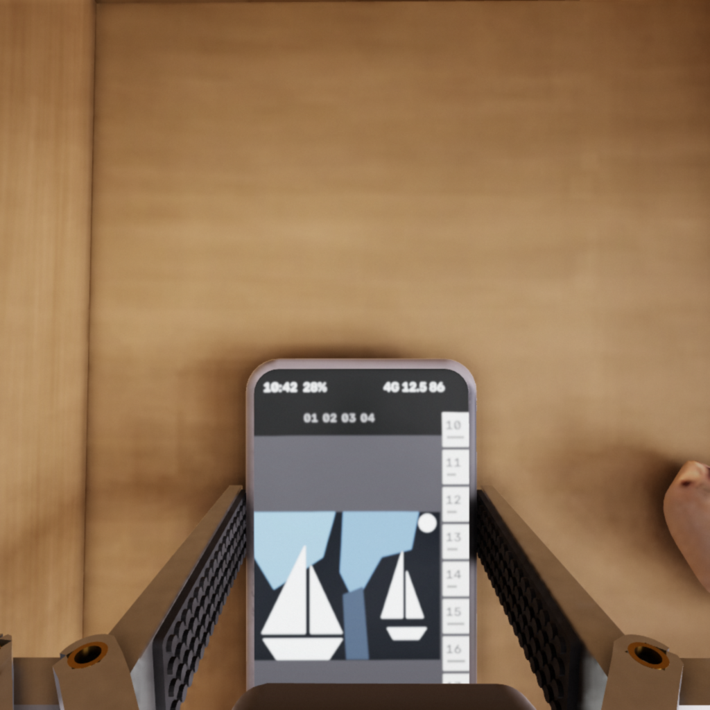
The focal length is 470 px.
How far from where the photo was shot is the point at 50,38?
0.529ft

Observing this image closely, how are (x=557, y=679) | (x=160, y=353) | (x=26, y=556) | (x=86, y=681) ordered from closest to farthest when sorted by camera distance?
1. (x=86, y=681)
2. (x=557, y=679)
3. (x=26, y=556)
4. (x=160, y=353)

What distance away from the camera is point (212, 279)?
0.183 m

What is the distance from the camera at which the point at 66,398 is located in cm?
16.9

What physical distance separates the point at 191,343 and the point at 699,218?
7.96 inches

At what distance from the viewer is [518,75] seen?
187 millimetres

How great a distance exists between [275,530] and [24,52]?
170mm

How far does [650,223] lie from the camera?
18.4 centimetres

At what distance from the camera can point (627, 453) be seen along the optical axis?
0.180m

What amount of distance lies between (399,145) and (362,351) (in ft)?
0.270

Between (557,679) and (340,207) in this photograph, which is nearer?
(557,679)

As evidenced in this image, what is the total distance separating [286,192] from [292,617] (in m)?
0.151

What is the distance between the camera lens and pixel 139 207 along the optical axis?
184 mm

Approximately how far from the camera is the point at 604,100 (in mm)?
186

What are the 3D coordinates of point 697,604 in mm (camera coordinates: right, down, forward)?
(128, 93, 177)

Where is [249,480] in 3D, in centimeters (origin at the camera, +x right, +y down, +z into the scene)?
(-3.4, 4.1, 15.3)

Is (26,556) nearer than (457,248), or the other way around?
(26,556)

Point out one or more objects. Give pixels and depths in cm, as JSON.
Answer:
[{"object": "smartphone", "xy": [383, 595], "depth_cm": 15.3}]
